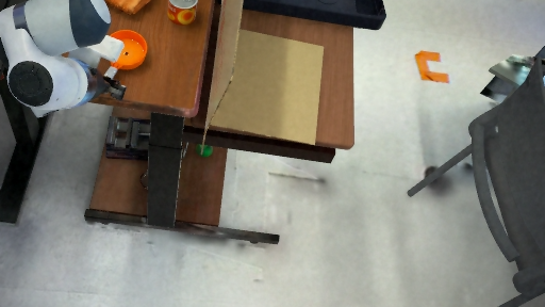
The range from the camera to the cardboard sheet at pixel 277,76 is 1.58m.
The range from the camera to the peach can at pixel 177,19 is 1.43m.
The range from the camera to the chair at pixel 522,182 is 1.57m.
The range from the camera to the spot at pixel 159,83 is 1.35m.
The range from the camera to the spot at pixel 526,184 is 1.56m.
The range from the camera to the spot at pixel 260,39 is 1.63m.
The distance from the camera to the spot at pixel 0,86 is 1.73m.
